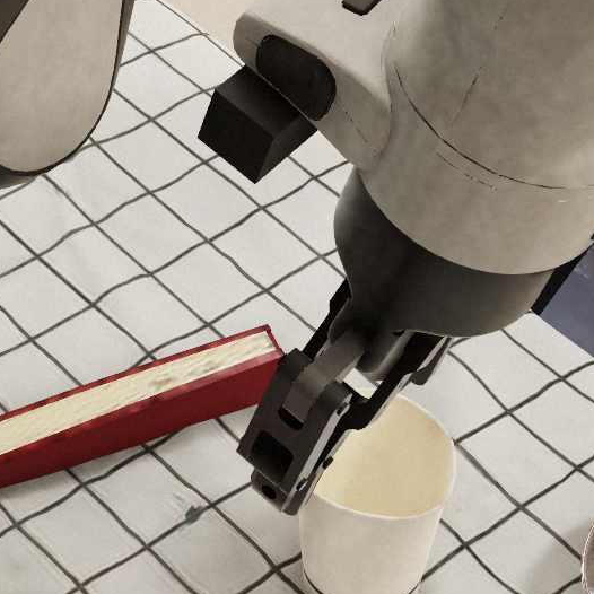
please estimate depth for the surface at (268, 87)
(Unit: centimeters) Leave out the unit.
75.2
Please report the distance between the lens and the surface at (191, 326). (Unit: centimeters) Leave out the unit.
119.0
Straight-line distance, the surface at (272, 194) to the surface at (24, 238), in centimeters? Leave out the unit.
13.5
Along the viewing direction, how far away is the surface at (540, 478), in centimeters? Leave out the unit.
112.4
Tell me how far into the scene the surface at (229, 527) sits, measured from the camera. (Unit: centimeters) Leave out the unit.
109.3
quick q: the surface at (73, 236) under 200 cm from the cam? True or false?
True.
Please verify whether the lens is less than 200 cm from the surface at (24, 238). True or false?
True.
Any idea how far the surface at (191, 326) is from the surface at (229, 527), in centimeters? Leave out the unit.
13.5
